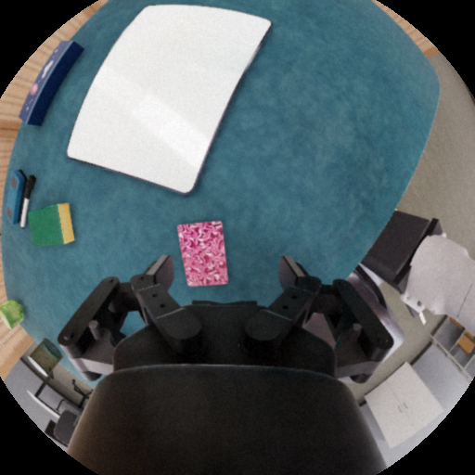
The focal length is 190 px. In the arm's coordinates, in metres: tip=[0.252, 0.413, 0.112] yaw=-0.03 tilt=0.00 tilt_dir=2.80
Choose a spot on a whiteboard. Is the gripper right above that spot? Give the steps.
Whiteboard: pixel (167, 134)
Where the gripper would land: (227, 234)
Error right in the image ≈ -0.075 m
Error up in the image ≈ 0.125 m
Image right, in the arm's axes = (cos(yaw), sin(yaw)) = (cos(-0.03), sin(-0.03)) = (1.000, -0.030)
Image up, in the arm's axes = (-sin(yaw), cos(yaw)) = (0.030, 1.000)
Move = error right * image right + error up * image up = -0.075 * (1.000, -0.030) + 0.125 * (0.030, 1.000) = (-0.071, 0.127) m
Goal = tip + move = (0.252, 0.413) + (-0.071, 0.127) = (0.181, 0.540) m
Distance to move = sqrt((-0.071)^2 + 0.127^2) = 0.145 m
Lined up (within 0.02 m)? 0.145 >= 0.02, so no
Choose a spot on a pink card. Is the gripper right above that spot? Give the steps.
Pink card: pixel (204, 246)
Where the gripper would land: (227, 234)
Error right in the image ≈ -0.030 m
Error up in the image ≈ -0.015 m
Image right, in the arm's axes = (cos(yaw), sin(yaw)) = (cos(-0.03), sin(-0.03)) = (1.000, -0.030)
Image up, in the arm's axes = (-sin(yaw), cos(yaw)) = (0.030, 1.000)
Move = error right * image right + error up * image up = -0.030 * (1.000, -0.030) + (-0.015) * (0.030, 1.000) = (-0.030, -0.014) m
Goal = tip + move = (0.252, 0.413) + (-0.030, -0.014) = (0.222, 0.399) m
Distance to move = sqrt((-0.030)^2 + (-0.014)^2) = 0.033 m
Lined up (within 0.02 m)? 0.033 >= 0.02, so no
